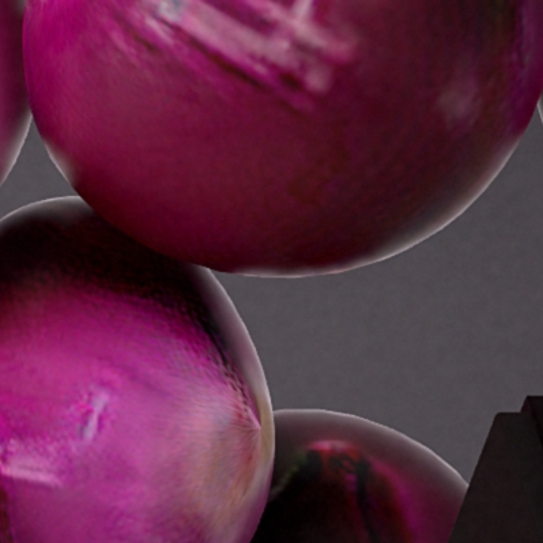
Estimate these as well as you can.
| the spot at pixel (383, 441) forward distance from tips along the approach axis | 2.9 inches. |
| the spot at pixel (44, 238) forward distance from tips along the approach axis | 3.0 inches. |
| the spot at pixel (383, 441) left-right relation to gripper | Right. |
| the spot at pixel (44, 238) left/right from fingers | 0.6 inches to the left. |
